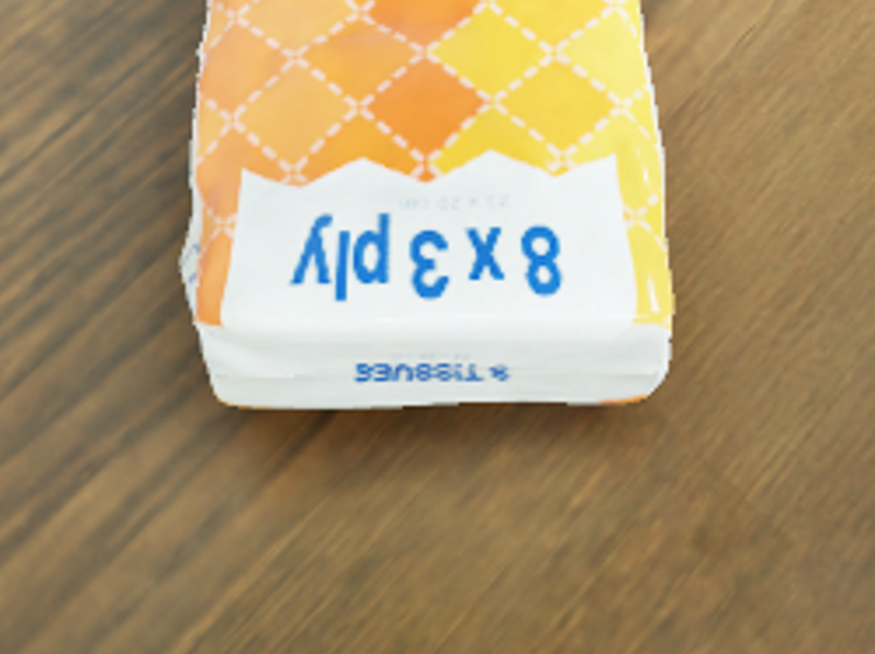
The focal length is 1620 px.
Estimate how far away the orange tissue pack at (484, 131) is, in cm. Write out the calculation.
Actual size: about 5.4 cm
Edges: (193, 131), (657, 131)
Apparent size = 657 - 193 = 464 px
Distance = focal length * actual size / apparent size = 1620 * 5.4 / 464 = 18.9 cm
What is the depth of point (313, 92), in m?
0.19
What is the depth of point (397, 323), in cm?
17.4
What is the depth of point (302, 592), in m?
0.18
